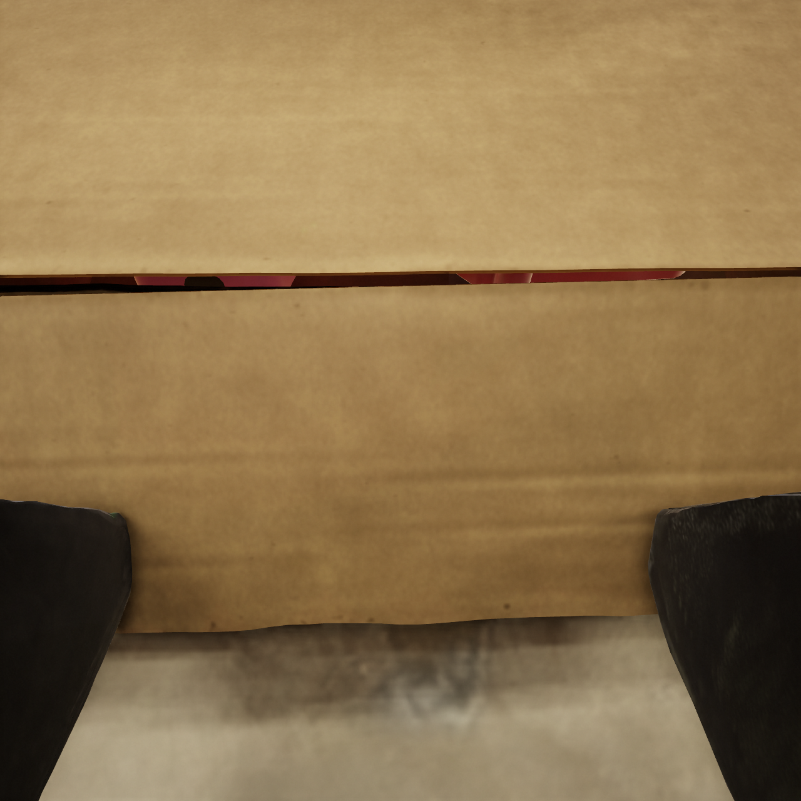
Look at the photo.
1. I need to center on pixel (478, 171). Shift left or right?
right
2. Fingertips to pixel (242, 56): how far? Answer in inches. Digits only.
3.2
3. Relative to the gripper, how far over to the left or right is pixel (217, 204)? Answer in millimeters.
25 to the left
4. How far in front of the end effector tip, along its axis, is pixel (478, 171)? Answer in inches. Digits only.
1.2
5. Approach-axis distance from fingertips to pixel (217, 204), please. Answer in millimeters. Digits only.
25
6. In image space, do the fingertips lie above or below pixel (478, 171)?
below
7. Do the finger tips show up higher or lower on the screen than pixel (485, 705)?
higher
